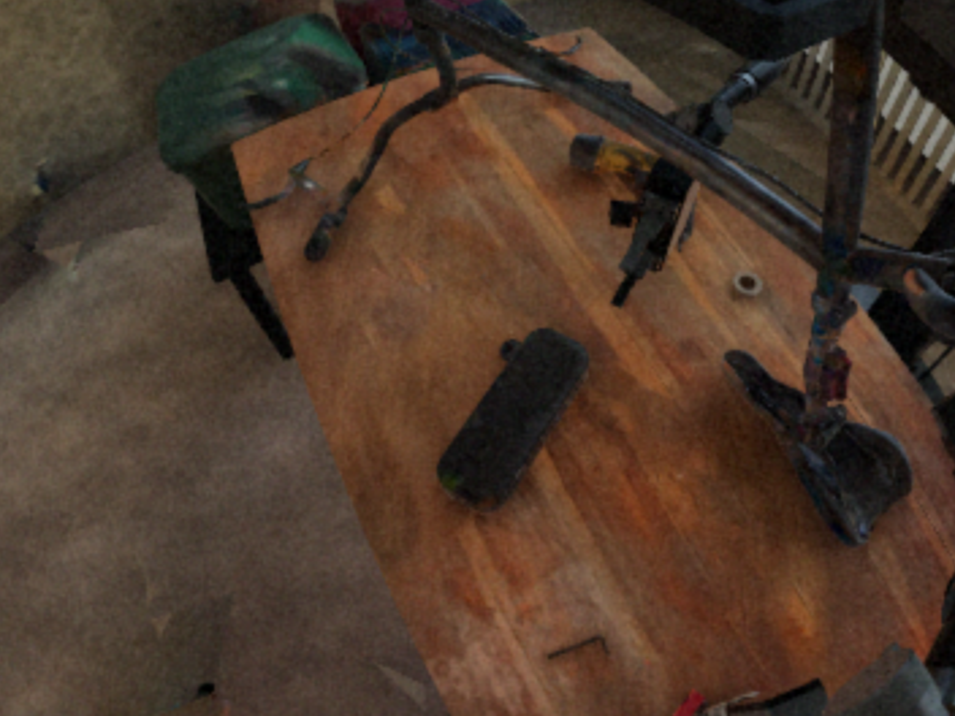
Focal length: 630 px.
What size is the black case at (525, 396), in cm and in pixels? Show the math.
True size: about 22.1 cm
Edge pixels: (466, 507), (559, 333)
Apparent size = sqrt((559 - 466)^2 + (507 - 333)^2) = 197 px
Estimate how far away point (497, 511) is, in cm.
66.9
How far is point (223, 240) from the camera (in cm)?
127.2
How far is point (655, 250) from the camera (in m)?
0.693
